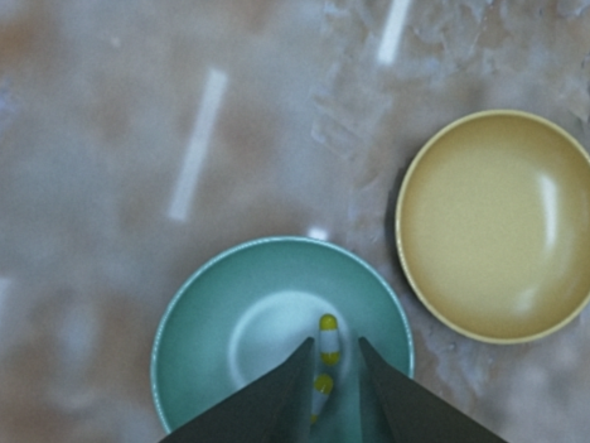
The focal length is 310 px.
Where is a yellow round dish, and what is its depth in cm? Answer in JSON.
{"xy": [484, 189], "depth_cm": 14.6}
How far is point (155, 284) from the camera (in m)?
0.13
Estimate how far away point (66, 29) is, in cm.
12.7
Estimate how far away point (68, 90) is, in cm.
12.7
